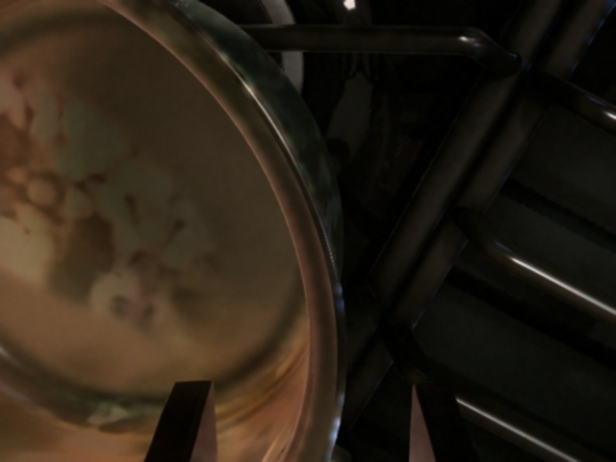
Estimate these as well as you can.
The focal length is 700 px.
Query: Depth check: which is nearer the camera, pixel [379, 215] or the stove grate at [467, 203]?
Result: the stove grate at [467, 203]
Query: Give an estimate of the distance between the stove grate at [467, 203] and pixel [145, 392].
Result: 14.0 cm
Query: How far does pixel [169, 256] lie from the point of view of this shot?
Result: 24.9 cm
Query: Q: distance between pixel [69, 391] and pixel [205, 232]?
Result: 8.7 cm
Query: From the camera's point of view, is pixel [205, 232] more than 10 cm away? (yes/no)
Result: yes
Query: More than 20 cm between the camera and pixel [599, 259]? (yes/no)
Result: yes
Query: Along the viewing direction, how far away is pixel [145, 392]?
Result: 26.7 cm
